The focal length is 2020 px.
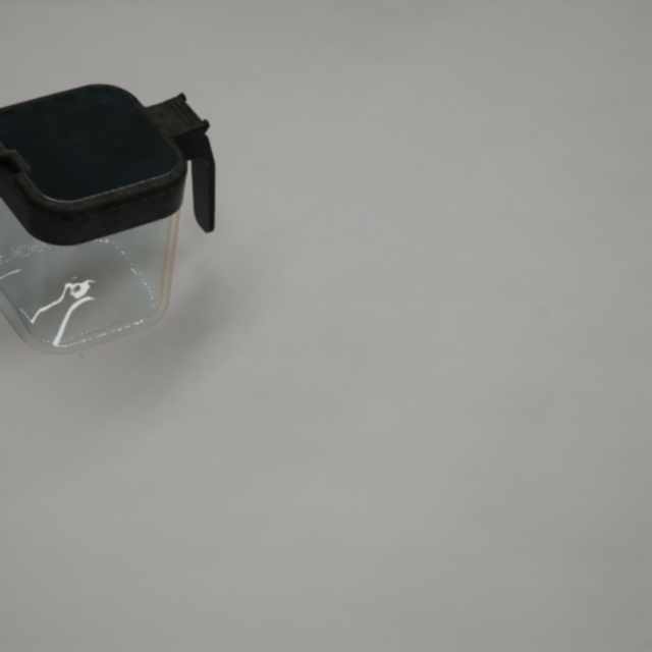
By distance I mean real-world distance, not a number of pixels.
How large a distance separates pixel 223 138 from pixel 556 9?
9.36 inches

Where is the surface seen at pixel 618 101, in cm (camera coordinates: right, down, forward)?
(15.9, -12.2, 109.7)

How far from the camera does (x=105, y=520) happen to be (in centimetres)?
83.6

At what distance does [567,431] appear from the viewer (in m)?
0.909

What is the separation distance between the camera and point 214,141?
3.366 feet

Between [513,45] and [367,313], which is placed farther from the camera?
[513,45]

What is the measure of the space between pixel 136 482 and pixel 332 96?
29.6 centimetres

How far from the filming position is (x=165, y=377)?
90.0cm

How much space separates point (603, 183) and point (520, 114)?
6.5 cm

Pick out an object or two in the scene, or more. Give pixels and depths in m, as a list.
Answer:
- clear glass jar (92, 267): 0.867 m

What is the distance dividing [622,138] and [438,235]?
0.140 metres

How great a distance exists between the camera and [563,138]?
42.02 inches

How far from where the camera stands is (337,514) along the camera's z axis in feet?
2.805

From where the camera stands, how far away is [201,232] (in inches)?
38.34

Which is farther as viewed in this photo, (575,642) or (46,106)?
(46,106)

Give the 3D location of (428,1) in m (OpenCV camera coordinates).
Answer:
(0.058, -0.183, 1.142)

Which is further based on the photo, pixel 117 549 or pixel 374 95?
pixel 374 95

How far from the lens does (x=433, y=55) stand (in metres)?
1.105
